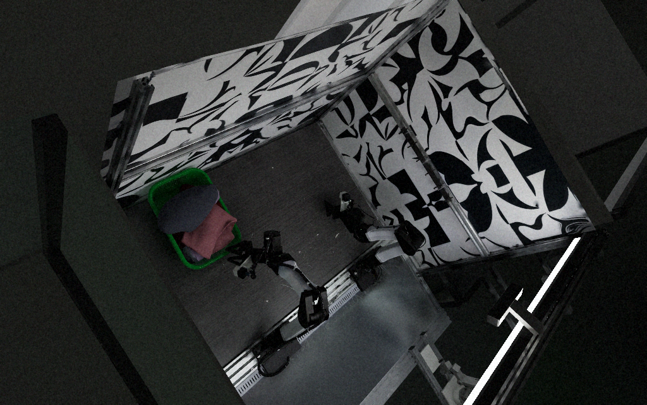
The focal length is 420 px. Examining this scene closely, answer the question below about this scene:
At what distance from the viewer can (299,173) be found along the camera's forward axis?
2104 millimetres

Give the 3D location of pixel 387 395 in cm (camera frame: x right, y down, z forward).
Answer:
(30.1, 90.6, 198.6)

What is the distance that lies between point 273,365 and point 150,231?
72.7 cm

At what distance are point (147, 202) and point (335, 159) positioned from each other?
97.8 centimetres

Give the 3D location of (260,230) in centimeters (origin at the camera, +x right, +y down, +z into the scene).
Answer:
(-28.5, 12.6, 189.5)

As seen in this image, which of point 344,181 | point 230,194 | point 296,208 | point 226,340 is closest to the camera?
point 226,340

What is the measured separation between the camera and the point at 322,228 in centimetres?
207.4

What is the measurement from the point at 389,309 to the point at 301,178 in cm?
79.4

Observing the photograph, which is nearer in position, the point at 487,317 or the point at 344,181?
the point at 487,317

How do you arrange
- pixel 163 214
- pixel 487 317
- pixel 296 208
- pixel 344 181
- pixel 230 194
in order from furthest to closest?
pixel 344 181, pixel 296 208, pixel 230 194, pixel 163 214, pixel 487 317

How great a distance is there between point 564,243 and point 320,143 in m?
1.217

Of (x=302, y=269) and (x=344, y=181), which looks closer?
(x=302, y=269)

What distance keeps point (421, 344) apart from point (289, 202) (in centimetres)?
99.7

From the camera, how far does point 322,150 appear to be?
2.226 m

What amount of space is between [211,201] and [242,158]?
0.396 meters

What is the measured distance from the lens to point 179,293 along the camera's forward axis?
163.7cm

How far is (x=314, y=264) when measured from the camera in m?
1.988

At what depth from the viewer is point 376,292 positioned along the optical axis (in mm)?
2126

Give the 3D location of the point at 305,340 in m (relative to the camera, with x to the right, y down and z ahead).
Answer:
(-0.079, 0.600, 1.847)

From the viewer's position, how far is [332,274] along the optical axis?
79.61 inches

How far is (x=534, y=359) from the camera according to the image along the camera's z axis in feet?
3.671

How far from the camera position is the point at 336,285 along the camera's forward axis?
2016 millimetres

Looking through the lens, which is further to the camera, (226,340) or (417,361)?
(417,361)
